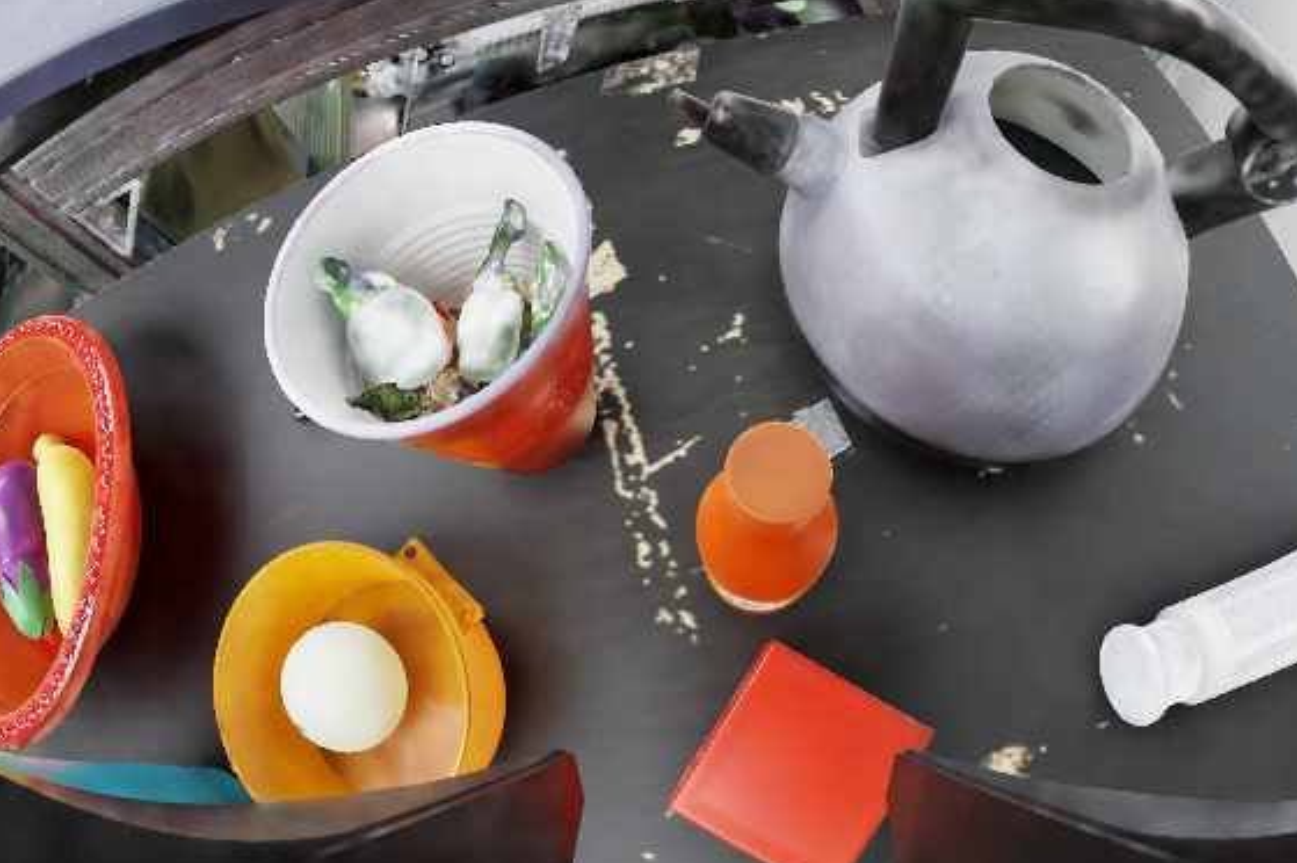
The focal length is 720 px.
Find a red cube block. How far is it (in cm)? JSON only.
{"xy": [815, 762], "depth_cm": 16.2}
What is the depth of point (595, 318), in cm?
24.4
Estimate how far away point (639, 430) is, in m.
0.233
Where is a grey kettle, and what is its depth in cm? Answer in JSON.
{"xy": [908, 228], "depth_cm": 17.1}
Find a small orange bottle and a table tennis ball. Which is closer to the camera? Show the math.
Small orange bottle: pixel (732, 560), depth ≈ 14.6 cm
Table tennis ball: pixel (360, 680), depth ≈ 17.6 cm
Depths: 14.6 < 17.6
Closer to the camera: small orange bottle
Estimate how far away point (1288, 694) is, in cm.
20.5
